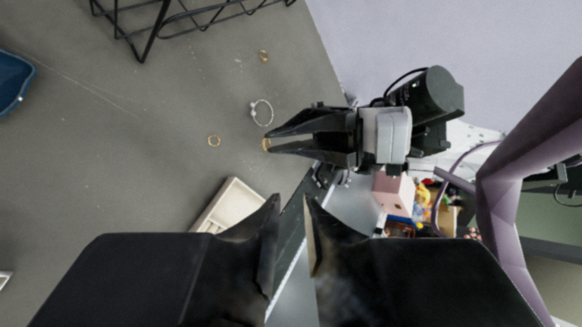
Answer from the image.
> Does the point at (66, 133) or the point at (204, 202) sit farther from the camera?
the point at (204, 202)
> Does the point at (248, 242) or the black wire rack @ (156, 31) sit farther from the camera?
the black wire rack @ (156, 31)
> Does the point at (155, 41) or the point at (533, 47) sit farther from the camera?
the point at (533, 47)
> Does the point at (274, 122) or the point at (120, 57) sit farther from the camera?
the point at (274, 122)
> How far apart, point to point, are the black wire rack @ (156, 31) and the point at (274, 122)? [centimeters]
25.8 centimeters
